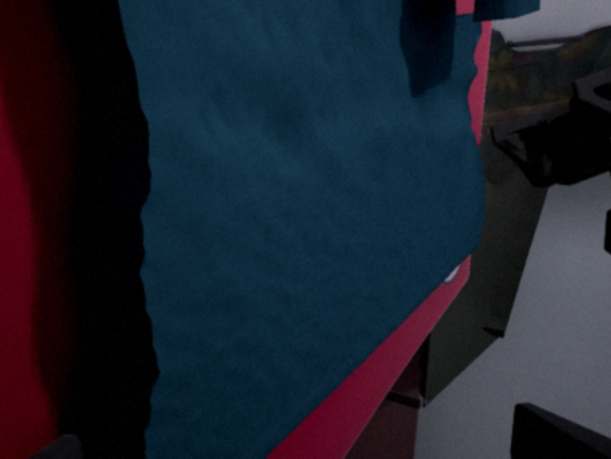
1. Sideways move to line up with the spot at pixel x=217, y=173, please.
Left 17 mm.
2. Which way in the onboard image, up or down, gets the tool pointing at the spot at pixel x=35, y=185?
Up.
3. In the wrist view, how should the gripper be shifted to sit in line with the spot at pixel x=41, y=287?
Left 56 mm; up 28 mm.
4. The spot at pixel x=35, y=185 sideways from the fingers: how far?
Left 56 mm.
5. From where this photo was taken, how far away is the spot at pixel x=41, y=287?
Around 115 mm.
6. How far in the gripper's pointing direction does the spot at pixel x=35, y=185 lie beyond the fingertips?
Around 22 mm.
